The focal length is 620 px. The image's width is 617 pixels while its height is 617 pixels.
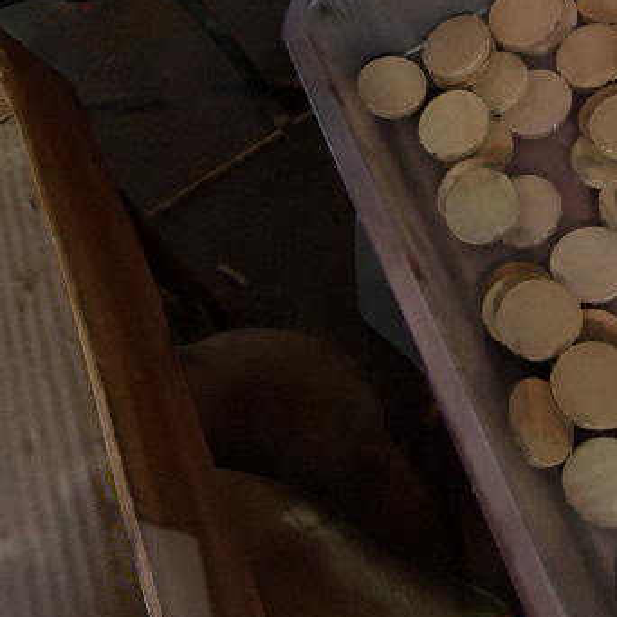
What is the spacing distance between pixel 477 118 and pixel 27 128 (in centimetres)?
19.2

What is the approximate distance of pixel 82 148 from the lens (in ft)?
0.949

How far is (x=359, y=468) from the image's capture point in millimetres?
560

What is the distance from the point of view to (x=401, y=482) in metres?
0.814

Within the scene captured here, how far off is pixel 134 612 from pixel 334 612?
0.137 m

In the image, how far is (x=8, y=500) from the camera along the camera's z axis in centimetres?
24.7

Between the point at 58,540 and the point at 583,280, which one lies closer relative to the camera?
the point at 58,540

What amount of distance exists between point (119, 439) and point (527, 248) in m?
0.187

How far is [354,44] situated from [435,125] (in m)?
0.060

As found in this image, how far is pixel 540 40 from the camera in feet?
0.945

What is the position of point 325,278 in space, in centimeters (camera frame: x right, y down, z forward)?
(3.2, -4.7, 98.9)

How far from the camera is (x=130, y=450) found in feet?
0.632

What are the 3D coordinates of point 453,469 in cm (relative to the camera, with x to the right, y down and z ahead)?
(19.2, 21.1, 79.4)

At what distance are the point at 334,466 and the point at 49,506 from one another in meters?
0.299

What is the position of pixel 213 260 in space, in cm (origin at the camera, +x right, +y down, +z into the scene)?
(-15.3, -8.0, 108.6)

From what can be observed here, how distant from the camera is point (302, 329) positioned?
3.171 feet

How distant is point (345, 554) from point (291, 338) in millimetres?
310

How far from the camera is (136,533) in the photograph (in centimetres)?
17.3

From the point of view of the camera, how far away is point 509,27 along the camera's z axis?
295 mm
